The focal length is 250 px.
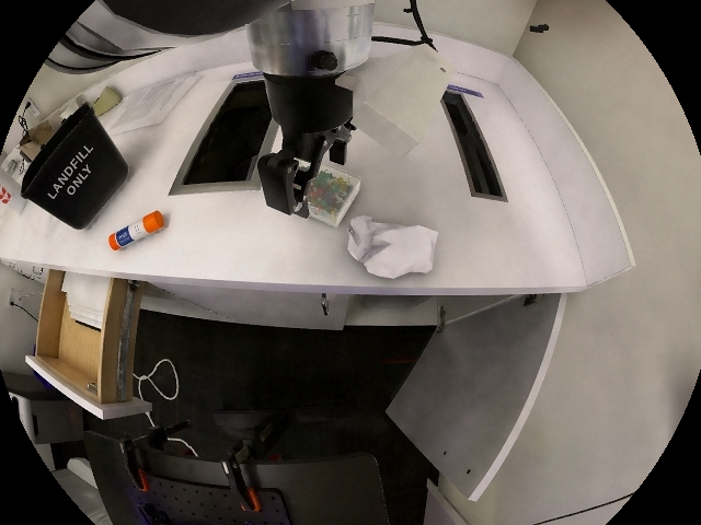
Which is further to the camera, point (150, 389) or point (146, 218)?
point (150, 389)

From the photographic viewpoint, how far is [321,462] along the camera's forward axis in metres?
0.27

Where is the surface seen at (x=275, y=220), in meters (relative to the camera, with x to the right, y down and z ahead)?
(-0.096, -0.054, 0.310)

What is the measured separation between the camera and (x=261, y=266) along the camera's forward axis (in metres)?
0.29

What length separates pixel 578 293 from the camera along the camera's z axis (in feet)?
1.11

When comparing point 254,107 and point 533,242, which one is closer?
point 533,242

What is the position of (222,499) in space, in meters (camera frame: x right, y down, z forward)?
(-0.188, 0.350, 0.219)

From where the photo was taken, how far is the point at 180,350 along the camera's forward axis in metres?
1.01

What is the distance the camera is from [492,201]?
0.34 m

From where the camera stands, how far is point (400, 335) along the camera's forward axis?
1105 millimetres

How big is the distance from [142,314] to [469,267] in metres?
1.53

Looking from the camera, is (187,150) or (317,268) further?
(187,150)

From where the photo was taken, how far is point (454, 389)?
20.79 inches

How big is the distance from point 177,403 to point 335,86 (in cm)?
140.5

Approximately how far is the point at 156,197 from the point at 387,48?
614 millimetres

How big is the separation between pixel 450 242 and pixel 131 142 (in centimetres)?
67.4

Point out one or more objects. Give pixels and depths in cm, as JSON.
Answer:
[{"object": "open wooden drawer", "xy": [95, 373], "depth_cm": 33.2}, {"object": "open cabinet door", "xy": [468, 380], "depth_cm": 49.8}, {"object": "orange glue stick", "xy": [122, 240], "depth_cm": 26.6}, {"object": "black landfill bin", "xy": [75, 198], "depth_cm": 23.4}, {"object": "crumpled white paper", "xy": [415, 253], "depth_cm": 27.0}, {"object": "printed paper sheet", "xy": [161, 105], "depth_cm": 41.7}]

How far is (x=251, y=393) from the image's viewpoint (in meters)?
0.97
